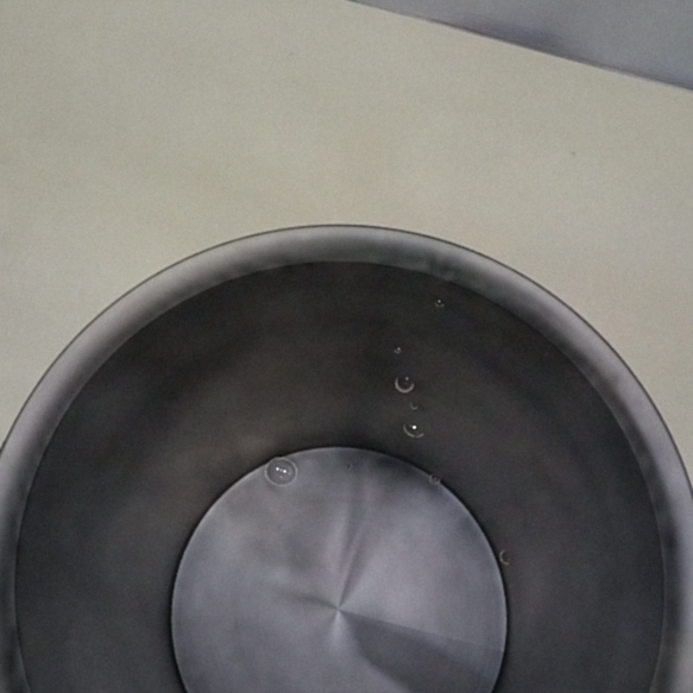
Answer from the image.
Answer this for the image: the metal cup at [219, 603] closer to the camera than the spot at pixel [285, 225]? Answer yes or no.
Yes
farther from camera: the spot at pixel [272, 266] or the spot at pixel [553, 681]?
The spot at pixel [553, 681]
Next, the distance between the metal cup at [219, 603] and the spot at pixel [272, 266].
3.0 inches
